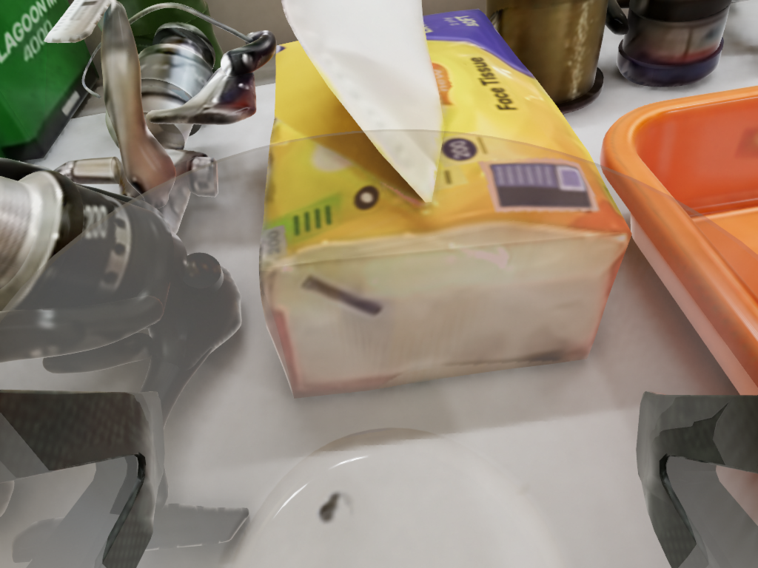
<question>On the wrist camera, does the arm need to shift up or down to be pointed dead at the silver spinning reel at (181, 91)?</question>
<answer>up</answer>
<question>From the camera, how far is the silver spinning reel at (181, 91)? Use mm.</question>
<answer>245</answer>
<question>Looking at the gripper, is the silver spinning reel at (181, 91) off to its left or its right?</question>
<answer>left</answer>
